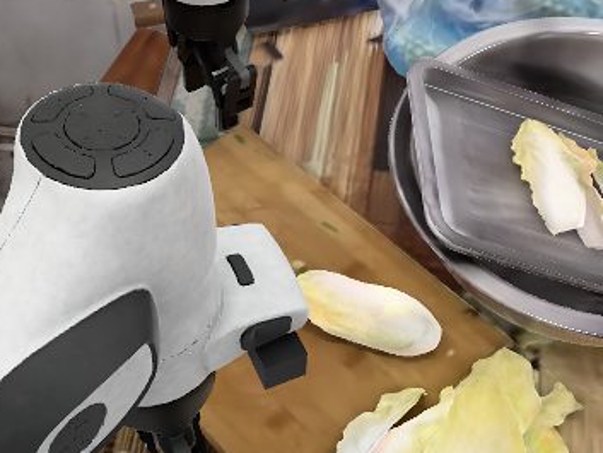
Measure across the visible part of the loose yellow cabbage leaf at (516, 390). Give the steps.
Physical size ≈ 6.2 cm
Edge pixels: (475, 364), (541, 406)
Size in pixels = √((541 − 475)² + (406 − 364)²) = 78 px
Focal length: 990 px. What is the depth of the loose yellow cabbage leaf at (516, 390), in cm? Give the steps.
Distance = focal length × physical size / size in pixels = 990 × 6.2 / 78 = 78.7 cm
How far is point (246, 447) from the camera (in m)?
0.819
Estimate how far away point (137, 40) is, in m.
1.555
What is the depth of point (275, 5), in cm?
116.3
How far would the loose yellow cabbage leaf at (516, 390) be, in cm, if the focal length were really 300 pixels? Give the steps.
Distance = focal length × physical size / size in pixels = 300 × 6.2 / 78 = 23.8 cm
